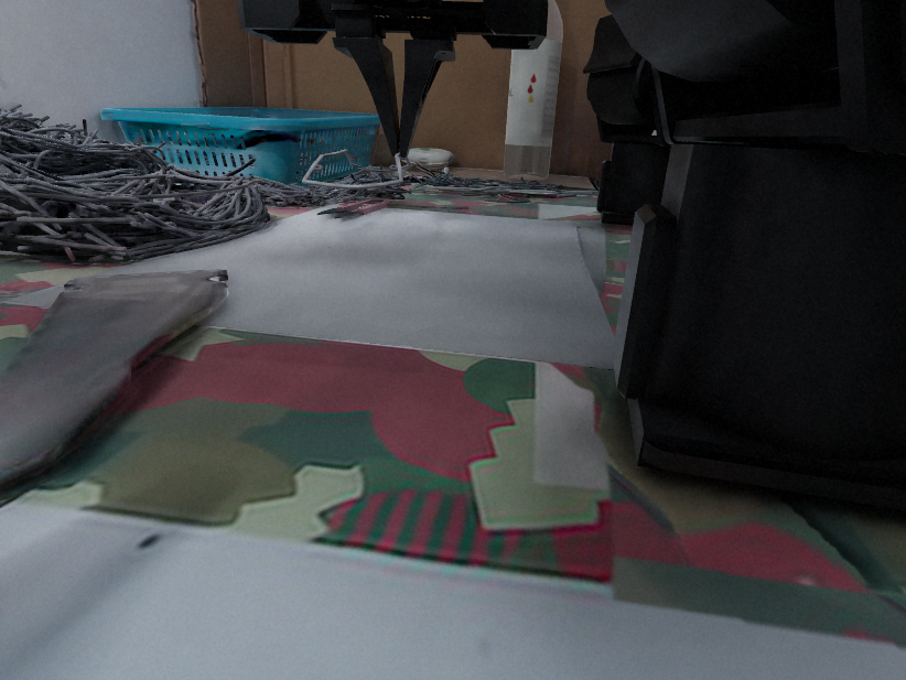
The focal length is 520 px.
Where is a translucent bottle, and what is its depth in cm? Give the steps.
Pixel: (540, 74)
Opposite edges: (510, 68), (558, 73)
Span in the image = sqrt((558 - 510)**2 + (73 - 68)**2) = 48 px
True span ~ 6.1 cm
Depth = focal length * true span / span in the image = 520 * 6.1 / 48 = 66.1 cm
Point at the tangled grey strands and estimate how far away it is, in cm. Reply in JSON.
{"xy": [452, 181], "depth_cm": 59.9}
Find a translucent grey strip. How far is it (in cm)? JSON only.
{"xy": [108, 335], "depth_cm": 14.8}
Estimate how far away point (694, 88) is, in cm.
13.6
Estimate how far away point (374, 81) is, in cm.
33.7
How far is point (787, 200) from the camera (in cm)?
9.1
